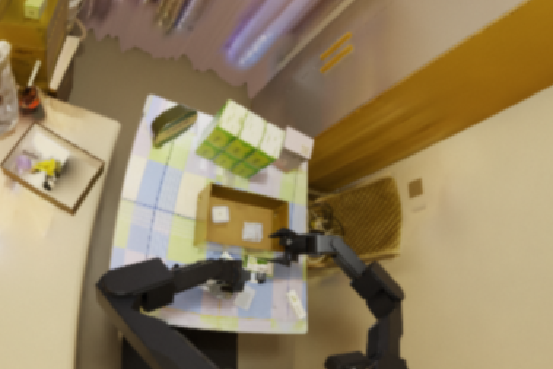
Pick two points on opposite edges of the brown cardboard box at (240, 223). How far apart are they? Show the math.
Physical size ≈ 23.7 cm
Edges: (236, 253), (246, 191)
Size in the image = √((246 - 236)² + (253 - 191)²) = 63 px
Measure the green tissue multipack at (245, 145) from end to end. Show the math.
Physical size ≈ 28.3 cm
Edges: (208, 124), (273, 161)
Size in the image = √((273 - 208)² + (161 - 124)²) = 75 px
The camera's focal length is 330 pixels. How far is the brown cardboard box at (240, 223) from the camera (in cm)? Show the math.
Depth = focal length · physical size / size in the image = 330 · 23.7 / 63 = 124.1 cm
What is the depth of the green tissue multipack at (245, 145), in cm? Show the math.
Depth = focal length · physical size / size in the image = 330 · 28.3 / 75 = 124.5 cm
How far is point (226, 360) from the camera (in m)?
1.442
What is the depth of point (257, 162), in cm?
120.8
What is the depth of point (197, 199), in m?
1.194
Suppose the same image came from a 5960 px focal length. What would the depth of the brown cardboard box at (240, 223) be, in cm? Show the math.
Depth = focal length · physical size / size in the image = 5960 · 23.7 / 63 = 2242.1 cm
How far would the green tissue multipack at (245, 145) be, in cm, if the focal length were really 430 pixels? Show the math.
Depth = focal length · physical size / size in the image = 430 · 28.3 / 75 = 162.3 cm
